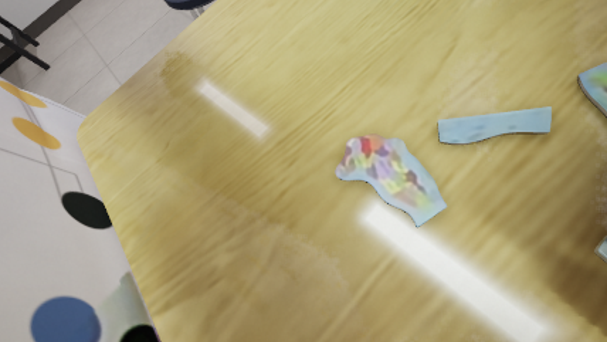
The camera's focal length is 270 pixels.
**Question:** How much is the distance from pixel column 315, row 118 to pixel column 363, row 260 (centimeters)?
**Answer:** 9.8 centimeters

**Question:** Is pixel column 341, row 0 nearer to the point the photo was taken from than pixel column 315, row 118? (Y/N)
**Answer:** N

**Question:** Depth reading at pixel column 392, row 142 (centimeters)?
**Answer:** 16.1 centimeters

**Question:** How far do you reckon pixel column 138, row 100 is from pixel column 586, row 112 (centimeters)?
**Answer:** 33.4 centimeters

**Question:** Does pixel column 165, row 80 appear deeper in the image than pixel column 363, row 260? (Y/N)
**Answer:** Y

